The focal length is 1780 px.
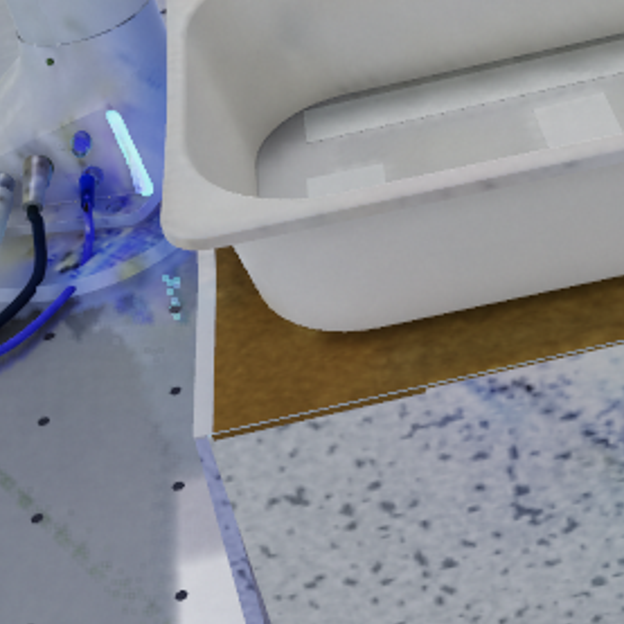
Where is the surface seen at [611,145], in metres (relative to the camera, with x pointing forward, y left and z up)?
(0.834, -0.142, 0.079)

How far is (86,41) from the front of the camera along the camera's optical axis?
1347 mm

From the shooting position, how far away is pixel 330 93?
3.648 feet

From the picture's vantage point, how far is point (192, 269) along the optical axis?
136.3 centimetres

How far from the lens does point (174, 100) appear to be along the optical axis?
3.126 ft

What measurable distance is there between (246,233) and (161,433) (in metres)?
0.398

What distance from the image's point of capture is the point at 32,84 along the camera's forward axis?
1.379 m

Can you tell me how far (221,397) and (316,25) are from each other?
28.5cm

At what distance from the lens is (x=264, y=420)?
2.923ft

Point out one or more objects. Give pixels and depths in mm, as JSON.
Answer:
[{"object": "white plastic bin", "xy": [350, 113], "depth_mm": 1095}]

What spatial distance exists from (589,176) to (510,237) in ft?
0.172

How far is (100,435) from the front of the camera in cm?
123.2

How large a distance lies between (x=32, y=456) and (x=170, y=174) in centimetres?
39.3

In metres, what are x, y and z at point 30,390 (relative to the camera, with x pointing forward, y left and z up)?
(1.290, 0.202, -0.056)

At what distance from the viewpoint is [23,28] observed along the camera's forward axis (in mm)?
1355
